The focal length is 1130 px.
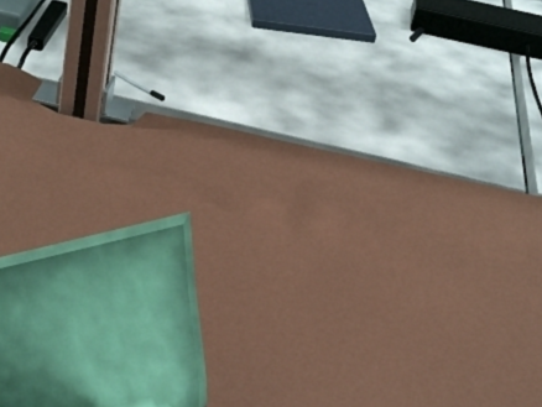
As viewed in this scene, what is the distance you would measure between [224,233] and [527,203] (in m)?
0.317

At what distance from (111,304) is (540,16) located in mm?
1328

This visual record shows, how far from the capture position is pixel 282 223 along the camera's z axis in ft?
3.240

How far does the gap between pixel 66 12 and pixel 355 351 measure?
1.895 ft

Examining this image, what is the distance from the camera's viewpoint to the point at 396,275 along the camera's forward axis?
3.146 ft

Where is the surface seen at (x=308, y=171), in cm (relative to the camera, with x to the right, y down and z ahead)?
(3.6, -3.0, 106.7)

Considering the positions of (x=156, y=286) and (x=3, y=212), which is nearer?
(x=156, y=286)

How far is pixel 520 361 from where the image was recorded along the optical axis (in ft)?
2.942

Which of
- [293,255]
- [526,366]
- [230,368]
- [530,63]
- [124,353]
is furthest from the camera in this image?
[530,63]

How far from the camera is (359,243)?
0.987m

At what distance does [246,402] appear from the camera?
2.628 feet

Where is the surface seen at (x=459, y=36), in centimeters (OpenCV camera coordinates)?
(23.2, -20.5, 138.4)

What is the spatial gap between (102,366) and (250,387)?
26.04 inches

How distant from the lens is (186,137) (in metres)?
1.070

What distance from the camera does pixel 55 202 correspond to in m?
0.950

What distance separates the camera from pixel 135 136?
105.9 cm

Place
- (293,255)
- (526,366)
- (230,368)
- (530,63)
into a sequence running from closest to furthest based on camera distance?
(230,368), (526,366), (293,255), (530,63)

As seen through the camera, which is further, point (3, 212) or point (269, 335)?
point (3, 212)

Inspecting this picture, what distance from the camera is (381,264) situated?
3.175ft

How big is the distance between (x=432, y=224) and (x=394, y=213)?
0.036 meters

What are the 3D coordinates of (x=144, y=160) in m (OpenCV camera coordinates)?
(-0.116, -0.040, 1.028)

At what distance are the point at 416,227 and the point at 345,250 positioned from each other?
0.283 ft

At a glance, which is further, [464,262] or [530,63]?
[530,63]
